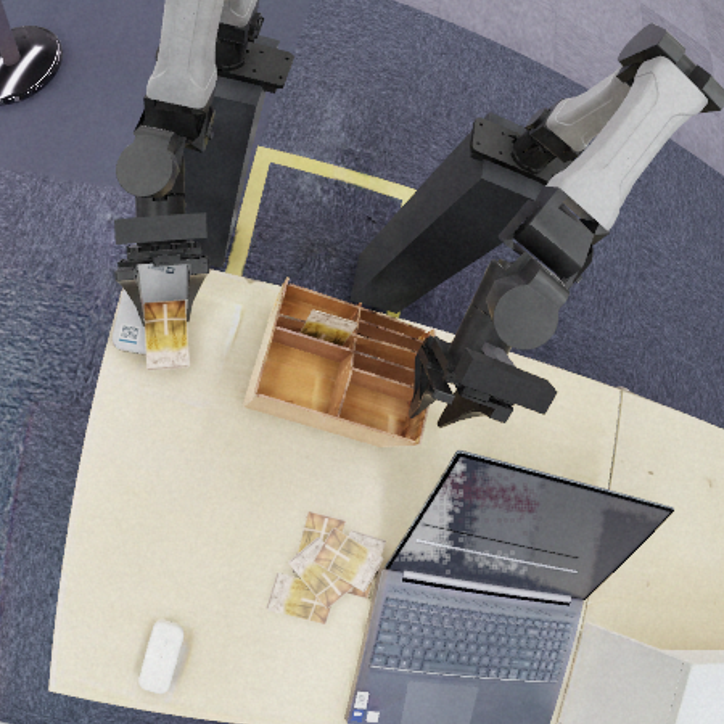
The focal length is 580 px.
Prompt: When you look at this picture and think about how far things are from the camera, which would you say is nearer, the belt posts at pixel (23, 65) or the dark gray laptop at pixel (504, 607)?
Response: That would be the dark gray laptop.

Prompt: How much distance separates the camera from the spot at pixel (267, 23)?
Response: About 1.69 meters.

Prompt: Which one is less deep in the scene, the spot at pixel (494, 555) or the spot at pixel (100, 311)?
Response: That's the spot at pixel (494, 555).

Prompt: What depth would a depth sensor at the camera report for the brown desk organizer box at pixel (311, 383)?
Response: Roughly 0.69 meters.

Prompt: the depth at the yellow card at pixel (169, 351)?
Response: Approximately 0.69 meters.

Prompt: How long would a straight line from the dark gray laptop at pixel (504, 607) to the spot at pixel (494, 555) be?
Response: Best guess: 0.11 meters.

